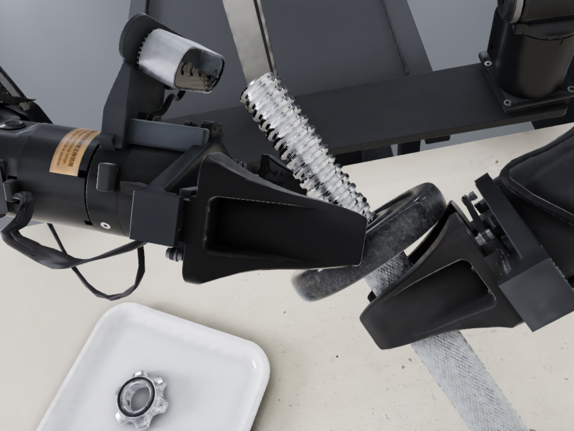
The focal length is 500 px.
The photo places the silver star nut at pixel (125, 396) at a depth of 19.1 inches.
From the viewpoint of this photo, the silver dumbbell bar at pixel (278, 107) is 10.2 inches away.
From the viewpoint of this photo, pixel (201, 119) is 25.5 inches away.
Along the camera's viewing axis, pixel (45, 168) is 10.4 inches out.
The distance from pixel (201, 119) to the silver dumbbell bar at pixel (278, 107) is 16.1 inches.
Comparing pixel (284, 243) and pixel (175, 395), the smaller distance from the camera belongs to pixel (284, 243).
